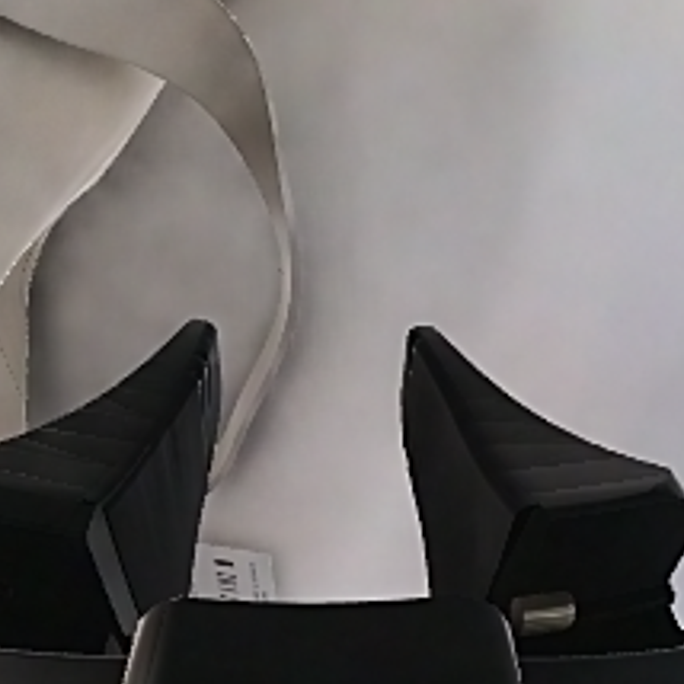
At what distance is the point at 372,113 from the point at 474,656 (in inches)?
7.99

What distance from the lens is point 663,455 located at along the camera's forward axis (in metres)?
0.166

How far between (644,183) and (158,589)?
0.166 meters

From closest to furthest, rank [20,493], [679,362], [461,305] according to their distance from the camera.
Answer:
[20,493] → [679,362] → [461,305]

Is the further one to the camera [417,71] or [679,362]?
[417,71]

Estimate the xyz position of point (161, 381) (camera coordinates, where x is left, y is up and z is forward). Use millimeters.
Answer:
(28, -7, 90)

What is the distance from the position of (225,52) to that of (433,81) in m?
0.075

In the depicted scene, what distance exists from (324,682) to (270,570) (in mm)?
223

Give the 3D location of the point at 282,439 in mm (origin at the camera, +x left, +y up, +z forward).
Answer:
(22, -39, 231)

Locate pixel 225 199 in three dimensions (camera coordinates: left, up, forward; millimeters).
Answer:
(49, 59, 240)

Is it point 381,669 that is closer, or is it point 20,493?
point 381,669

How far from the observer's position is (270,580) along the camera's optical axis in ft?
0.770

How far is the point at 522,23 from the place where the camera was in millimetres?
175

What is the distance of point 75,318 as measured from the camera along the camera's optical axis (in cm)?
29.3

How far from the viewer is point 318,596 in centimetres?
22.8

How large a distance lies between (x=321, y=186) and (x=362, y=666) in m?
0.204

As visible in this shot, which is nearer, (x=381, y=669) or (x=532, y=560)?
(x=381, y=669)

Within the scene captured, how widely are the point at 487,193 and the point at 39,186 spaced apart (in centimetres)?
14.7

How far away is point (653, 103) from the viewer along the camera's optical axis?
0.518 ft

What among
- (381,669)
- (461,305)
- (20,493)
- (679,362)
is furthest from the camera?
(461,305)

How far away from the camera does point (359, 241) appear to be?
0.211 m

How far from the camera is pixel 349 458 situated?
21.8 cm

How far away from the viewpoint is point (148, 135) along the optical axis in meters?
0.262
